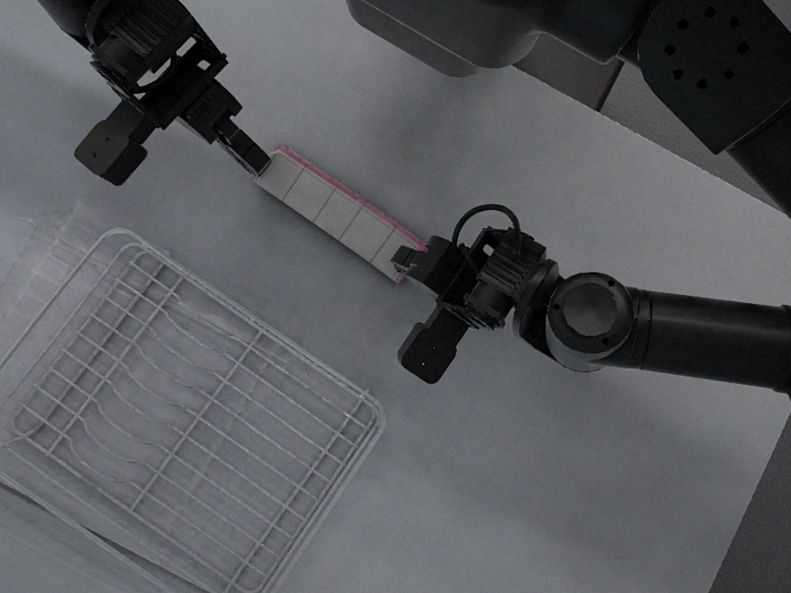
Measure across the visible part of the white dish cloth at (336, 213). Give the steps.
Physical span ≈ 6.3 cm
Endpoints: (325, 230), (352, 191)
Span in pixels = √((352 − 325)² + (230 − 191)²) = 47 px
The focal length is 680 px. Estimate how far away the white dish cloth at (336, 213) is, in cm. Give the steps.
Depth = focal length × physical span / span in pixels = 680 × 6.3 / 47 = 91.1 cm
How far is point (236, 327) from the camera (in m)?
0.89
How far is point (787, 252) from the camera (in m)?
0.95
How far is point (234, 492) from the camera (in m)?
0.87
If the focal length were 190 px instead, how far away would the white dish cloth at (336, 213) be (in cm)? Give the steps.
Depth = focal length × physical span / span in pixels = 190 × 6.3 / 47 = 25.5 cm
